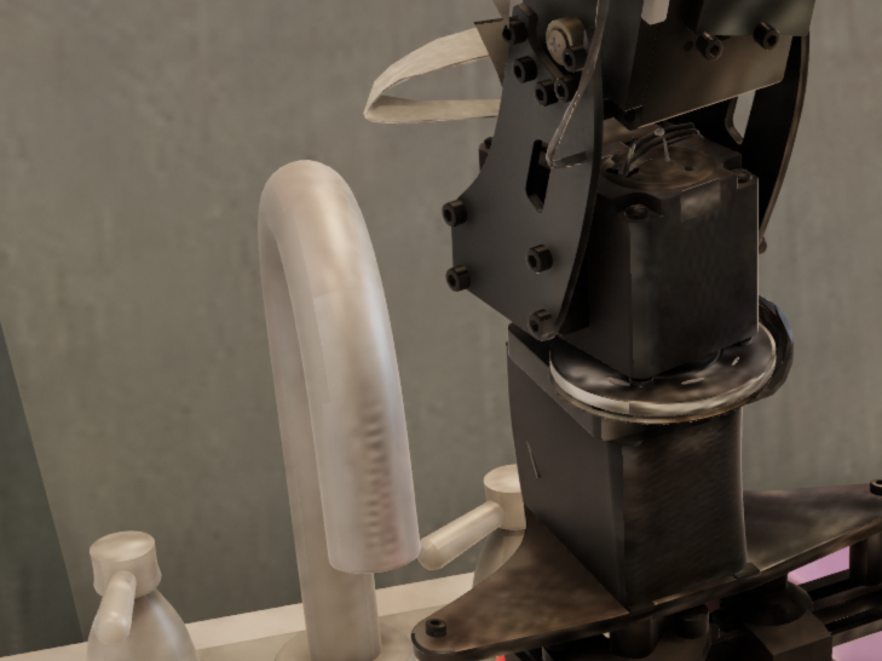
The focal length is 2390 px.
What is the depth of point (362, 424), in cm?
49.0
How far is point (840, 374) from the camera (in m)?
0.758
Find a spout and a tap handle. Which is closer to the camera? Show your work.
Spout: pixel (334, 500), depth ~ 49.8 cm
Tap handle: pixel (145, 657), depth ~ 58.9 cm
Compare the depths: 49.8 < 58.9
Closer: spout
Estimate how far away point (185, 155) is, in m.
0.671
